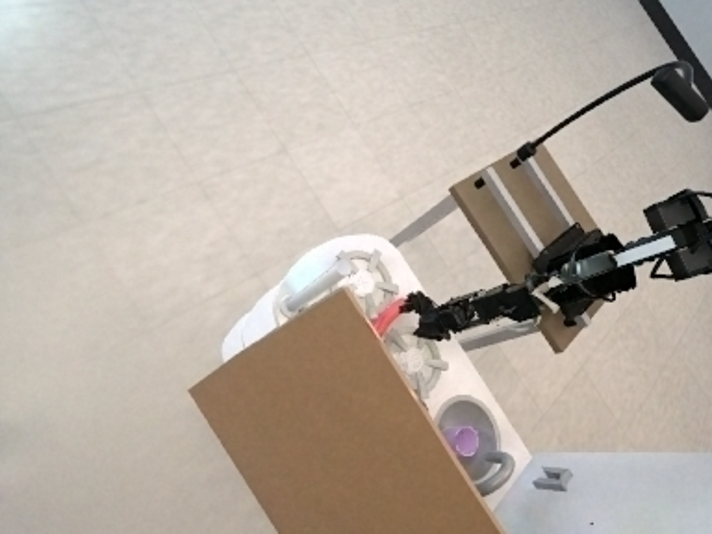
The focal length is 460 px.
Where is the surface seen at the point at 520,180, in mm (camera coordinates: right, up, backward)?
(369, 193, -1014)

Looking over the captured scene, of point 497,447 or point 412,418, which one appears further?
point 497,447

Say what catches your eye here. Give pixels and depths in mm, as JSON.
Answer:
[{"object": "spout", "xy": [505, 466], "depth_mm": 675}]

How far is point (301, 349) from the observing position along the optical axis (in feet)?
1.996

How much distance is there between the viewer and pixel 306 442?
0.734 m

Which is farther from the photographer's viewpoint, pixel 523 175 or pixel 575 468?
pixel 523 175

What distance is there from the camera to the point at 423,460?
20.18 inches

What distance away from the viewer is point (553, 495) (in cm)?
75.5

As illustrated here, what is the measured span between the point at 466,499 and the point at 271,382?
0.357 m

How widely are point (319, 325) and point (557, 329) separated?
58.0cm

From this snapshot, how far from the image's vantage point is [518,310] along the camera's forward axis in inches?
24.60

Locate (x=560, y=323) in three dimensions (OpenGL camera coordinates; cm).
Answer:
(41.9, -11.6, -91.9)

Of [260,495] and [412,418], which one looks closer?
[412,418]

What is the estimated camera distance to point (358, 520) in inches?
28.37

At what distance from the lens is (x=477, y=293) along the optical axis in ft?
2.152

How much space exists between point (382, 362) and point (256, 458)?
614mm

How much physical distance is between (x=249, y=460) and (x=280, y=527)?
0.647 ft

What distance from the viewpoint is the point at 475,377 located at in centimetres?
90.1
